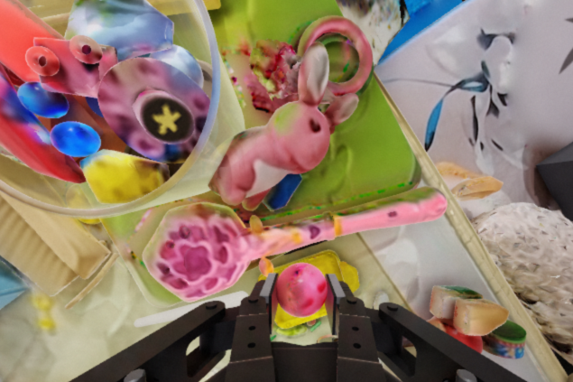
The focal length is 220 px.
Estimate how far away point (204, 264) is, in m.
0.19
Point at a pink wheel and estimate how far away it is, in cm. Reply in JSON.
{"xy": [171, 112], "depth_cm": 11.4}
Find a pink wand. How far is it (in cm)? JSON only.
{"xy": [194, 238], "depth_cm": 18.2}
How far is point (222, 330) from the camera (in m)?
0.10
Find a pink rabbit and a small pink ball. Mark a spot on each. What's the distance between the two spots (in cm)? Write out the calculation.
Pink rabbit: pixel (291, 140), depth ≈ 14.3 cm
Small pink ball: pixel (303, 301), depth ≈ 12.5 cm
Gap in the image plane ≈ 10.0 cm
Depth gap = 14.3 − 12.5 = 1.8 cm
Straight-line distance = √(gap in the image plane² + depth gap²) = √(10.0² + 1.8²) = 10.2 cm
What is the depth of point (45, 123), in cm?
13.1
